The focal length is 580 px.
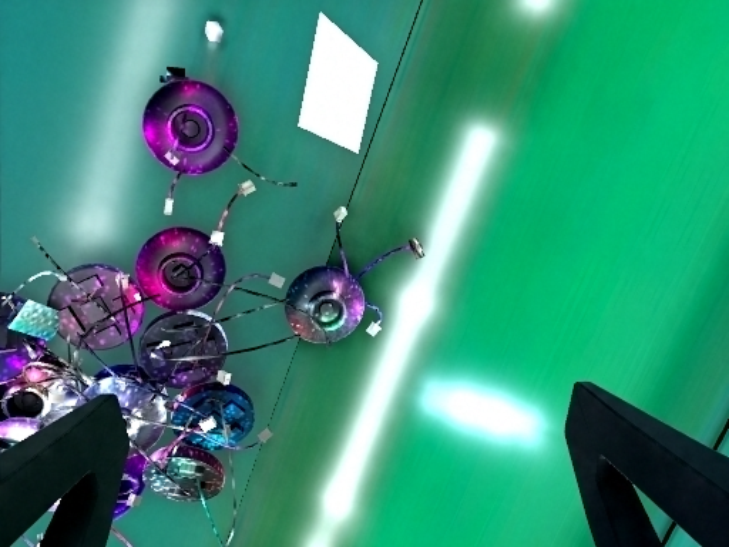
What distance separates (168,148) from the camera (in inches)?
10.16

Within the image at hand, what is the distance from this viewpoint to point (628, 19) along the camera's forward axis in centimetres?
30.4

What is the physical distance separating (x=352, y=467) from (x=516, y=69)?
24.3 centimetres

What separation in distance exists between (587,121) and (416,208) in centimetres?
10.6

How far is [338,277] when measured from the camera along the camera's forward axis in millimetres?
295

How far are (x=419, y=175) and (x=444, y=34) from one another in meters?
0.07

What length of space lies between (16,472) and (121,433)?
0.03m

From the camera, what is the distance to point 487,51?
292 millimetres

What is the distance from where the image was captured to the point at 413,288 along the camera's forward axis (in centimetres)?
32.0

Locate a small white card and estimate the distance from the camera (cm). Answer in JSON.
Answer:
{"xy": [331, 97], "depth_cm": 28.0}

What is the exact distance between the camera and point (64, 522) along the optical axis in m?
0.10

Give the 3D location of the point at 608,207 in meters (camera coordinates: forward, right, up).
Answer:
(0.334, 0.142, 0.038)

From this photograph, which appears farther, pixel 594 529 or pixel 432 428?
pixel 432 428

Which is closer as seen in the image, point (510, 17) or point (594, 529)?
point (594, 529)

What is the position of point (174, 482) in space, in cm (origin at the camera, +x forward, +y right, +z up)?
(29.2, -9.6, -10.6)

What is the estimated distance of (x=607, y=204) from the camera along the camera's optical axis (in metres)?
0.33

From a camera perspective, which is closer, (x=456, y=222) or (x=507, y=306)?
(x=456, y=222)

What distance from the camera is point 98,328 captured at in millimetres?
273
